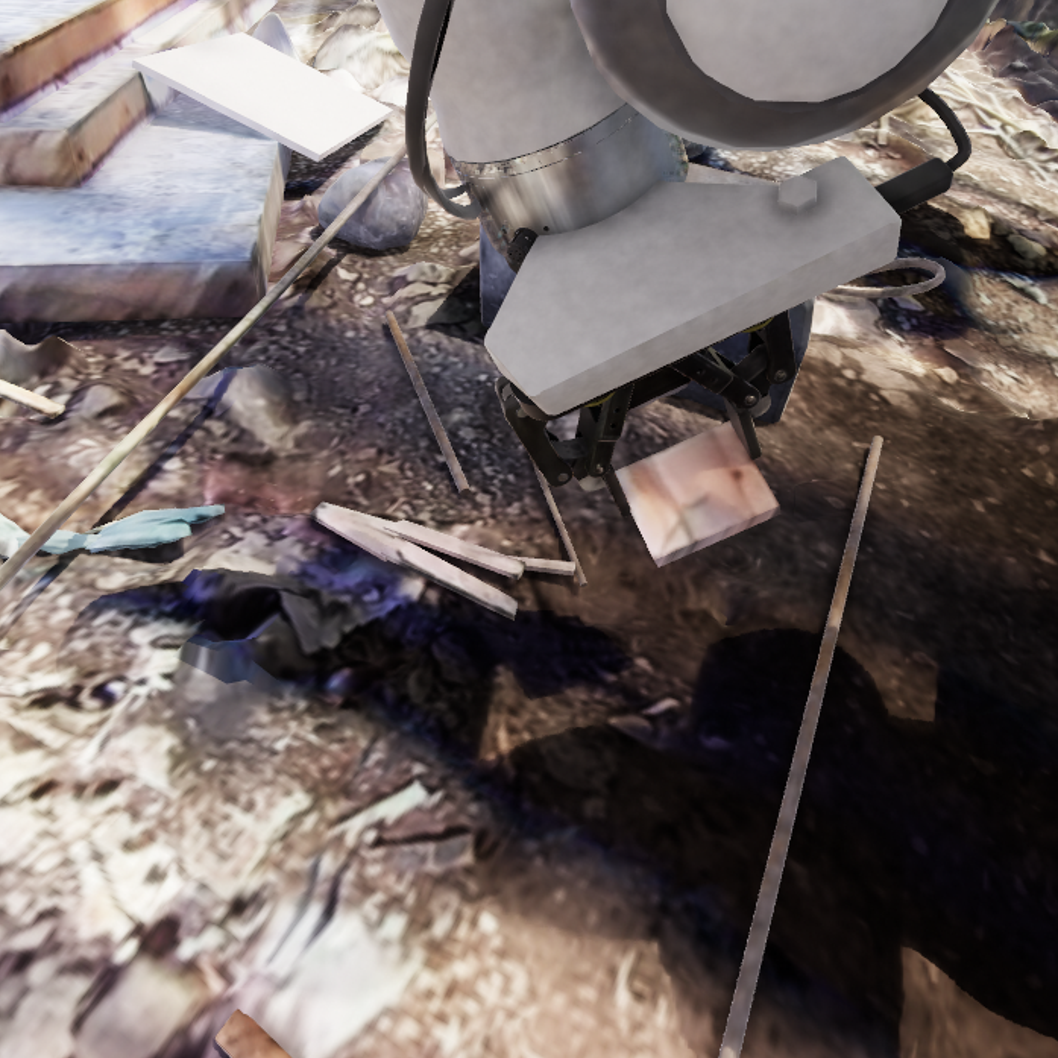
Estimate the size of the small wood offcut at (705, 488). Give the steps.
True span ≈ 7.1 cm
Endpoints: (635, 520), (757, 466)
Apparent span = sqrt((757 - 635)^2 + (520 - 466)^2) = 133 px
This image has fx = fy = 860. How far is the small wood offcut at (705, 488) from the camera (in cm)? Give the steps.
Depth = focal length * true span / apparent span = 860 * 7.1 / 133 = 45.9 cm
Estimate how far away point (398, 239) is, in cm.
89.3
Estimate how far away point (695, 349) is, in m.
0.299
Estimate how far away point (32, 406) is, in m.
0.703
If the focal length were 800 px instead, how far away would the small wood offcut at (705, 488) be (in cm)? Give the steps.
Depth = focal length * true span / apparent span = 800 * 7.1 / 133 = 42.7 cm
